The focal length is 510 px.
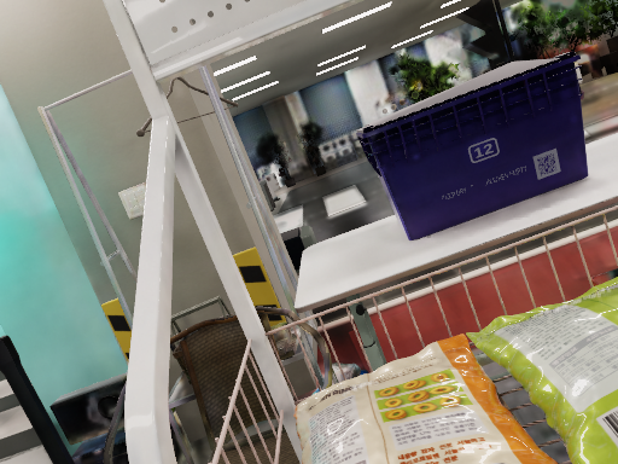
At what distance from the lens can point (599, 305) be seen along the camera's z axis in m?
0.36

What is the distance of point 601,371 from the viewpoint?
11.80 inches

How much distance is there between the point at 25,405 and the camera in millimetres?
1749

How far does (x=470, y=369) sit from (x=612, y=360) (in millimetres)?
102

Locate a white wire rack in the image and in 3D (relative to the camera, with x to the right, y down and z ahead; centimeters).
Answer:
(153, 36), at (-12.7, -16.0, 41.6)

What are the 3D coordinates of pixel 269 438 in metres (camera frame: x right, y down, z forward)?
(-0.110, 0.579, 1.424)

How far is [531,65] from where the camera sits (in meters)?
1.29

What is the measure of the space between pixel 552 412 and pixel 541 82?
1114mm

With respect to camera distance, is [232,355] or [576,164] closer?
[576,164]

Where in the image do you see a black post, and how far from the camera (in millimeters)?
(17,382), 1737 millimeters

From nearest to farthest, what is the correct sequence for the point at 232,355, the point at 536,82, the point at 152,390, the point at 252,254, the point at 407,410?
the point at 152,390
the point at 407,410
the point at 536,82
the point at 232,355
the point at 252,254

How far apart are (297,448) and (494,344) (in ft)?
0.68

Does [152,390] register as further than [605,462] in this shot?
No

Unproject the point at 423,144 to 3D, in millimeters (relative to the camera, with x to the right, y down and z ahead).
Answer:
(287, -220, 1275)

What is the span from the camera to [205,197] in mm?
444

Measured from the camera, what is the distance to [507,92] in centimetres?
123.9

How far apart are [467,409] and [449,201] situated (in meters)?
1.03

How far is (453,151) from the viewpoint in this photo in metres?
1.28

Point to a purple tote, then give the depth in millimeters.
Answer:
(423,145), 1276 millimeters

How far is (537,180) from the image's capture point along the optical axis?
1.29m
